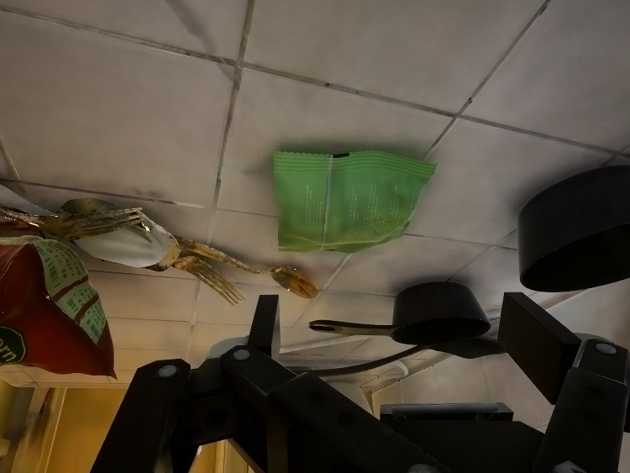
> I need the actual distance from the metal teaspoon at (288,274) to the spot at pixel (616,289), not the on-screen one.
I'd say 0.305 m.
> The black measuring cup at (438,311) from the green packet at (383,202), distance?
About 0.159 m apart.
> If you measured straight from the spot at pixel (7,191) to the spot at pixel (490,445) with a ruler, what would you get?
Best guess: 0.264 m.
> Based on this photo, what's the distance between the spot at pixel (458,182) and the spot at pixel (562,134)?
I get 0.061 m.
> Which is closer to where the photo was taken from, the spot at pixel (562,134) or the metal teaspoon at (288,274)?
the spot at pixel (562,134)
> How far does the spot at pixel (158,33) lie from the point of view of this shot?
That's 0.165 m.
